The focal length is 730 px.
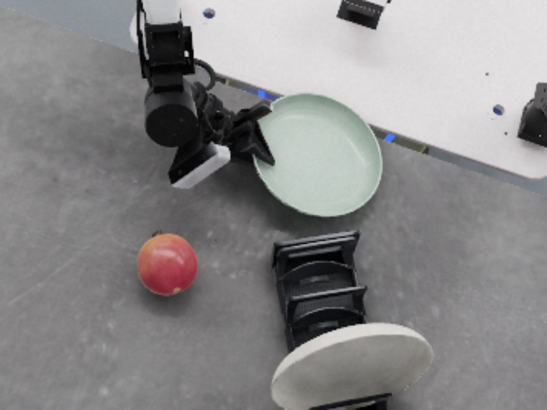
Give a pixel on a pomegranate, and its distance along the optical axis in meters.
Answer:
(179,266), 0.916 meters

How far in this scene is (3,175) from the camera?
100.9cm

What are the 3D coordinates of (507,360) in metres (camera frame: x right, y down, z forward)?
(0.317, 0.210, 0.991)

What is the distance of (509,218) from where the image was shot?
1064mm

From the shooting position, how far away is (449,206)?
1061 mm

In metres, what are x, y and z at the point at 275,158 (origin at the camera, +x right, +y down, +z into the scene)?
(0.003, -0.065, 1.032)

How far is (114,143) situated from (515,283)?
601 millimetres

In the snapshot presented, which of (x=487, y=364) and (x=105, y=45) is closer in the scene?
(x=487, y=364)

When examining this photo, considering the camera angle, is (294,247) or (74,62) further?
(74,62)

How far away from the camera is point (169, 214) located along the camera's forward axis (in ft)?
3.326

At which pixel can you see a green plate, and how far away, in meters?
[329, 135], 1.073 meters

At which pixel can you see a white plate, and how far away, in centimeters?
(344, 369), 89.9 centimeters

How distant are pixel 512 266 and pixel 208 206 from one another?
17.28 inches

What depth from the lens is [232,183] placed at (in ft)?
3.409

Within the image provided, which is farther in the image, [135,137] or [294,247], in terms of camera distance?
[135,137]

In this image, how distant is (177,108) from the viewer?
85.2 cm

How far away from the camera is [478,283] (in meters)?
1.025

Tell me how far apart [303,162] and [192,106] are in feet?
0.748

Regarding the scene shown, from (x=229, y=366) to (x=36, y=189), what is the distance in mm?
361

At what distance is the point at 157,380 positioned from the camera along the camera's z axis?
935 mm
